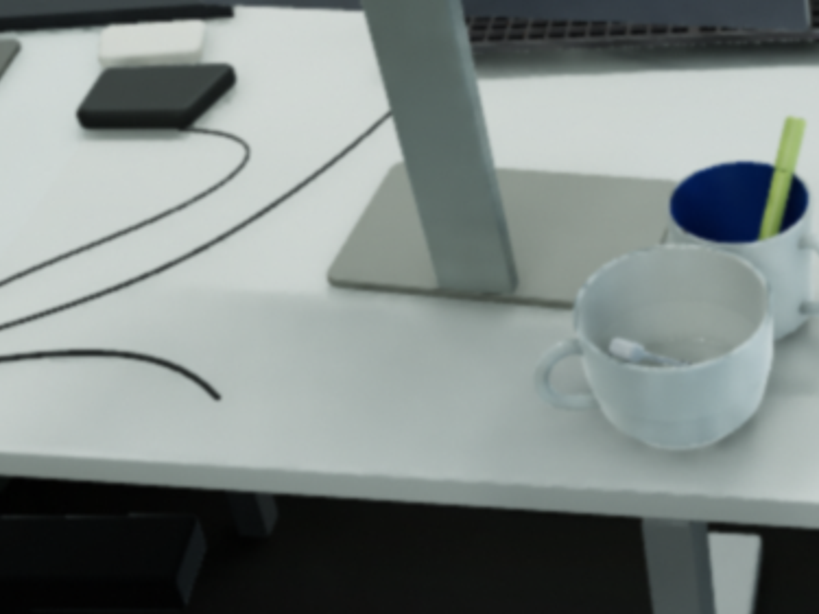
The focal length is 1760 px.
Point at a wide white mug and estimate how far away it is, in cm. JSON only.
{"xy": [619, 300], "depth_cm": 124.6}
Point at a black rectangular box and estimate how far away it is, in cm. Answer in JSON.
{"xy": [153, 97], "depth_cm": 163.3}
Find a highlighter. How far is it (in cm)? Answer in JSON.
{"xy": [772, 217], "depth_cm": 128.0}
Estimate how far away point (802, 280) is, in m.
1.27
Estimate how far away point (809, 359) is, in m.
1.27
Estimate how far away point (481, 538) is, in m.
2.33
